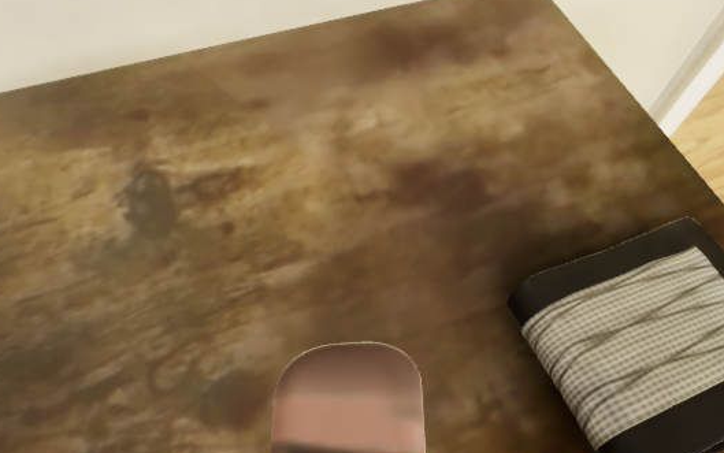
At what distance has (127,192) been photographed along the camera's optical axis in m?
0.295

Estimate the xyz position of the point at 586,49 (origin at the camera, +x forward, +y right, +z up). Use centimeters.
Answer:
(37.6, 14.8, 11.7)

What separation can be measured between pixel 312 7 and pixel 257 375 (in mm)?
263

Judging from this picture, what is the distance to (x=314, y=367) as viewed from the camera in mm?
162

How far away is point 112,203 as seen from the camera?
0.291m

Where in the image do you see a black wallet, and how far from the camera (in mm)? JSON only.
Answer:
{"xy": [657, 382], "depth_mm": 233}

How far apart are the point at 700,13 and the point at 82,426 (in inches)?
26.90

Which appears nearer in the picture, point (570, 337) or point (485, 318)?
point (570, 337)

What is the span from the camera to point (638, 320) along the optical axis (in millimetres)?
248

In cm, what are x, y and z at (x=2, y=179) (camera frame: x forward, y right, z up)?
(29.3, -19.5, 2.5)

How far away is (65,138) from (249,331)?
160 millimetres

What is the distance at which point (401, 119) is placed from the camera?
0.335m

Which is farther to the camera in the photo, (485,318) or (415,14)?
(415,14)

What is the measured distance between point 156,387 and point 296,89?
0.189 m

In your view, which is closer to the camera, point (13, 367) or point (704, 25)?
point (13, 367)

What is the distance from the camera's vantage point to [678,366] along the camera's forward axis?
0.237 metres

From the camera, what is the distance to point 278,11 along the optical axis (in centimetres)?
38.4

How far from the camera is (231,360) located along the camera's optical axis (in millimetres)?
255
